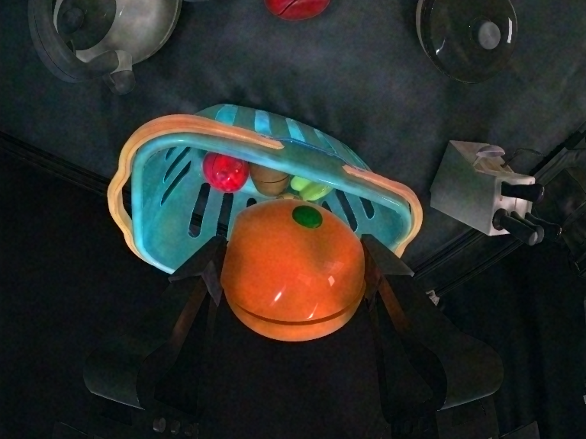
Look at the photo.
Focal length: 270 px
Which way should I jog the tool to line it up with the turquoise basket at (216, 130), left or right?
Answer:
Left
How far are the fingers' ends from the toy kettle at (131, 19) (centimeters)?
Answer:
20.3 centimeters
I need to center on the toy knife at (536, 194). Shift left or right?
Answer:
Right
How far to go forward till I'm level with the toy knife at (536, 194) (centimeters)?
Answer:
6.0 centimeters
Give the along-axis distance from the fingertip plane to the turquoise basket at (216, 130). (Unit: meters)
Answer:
0.069 meters
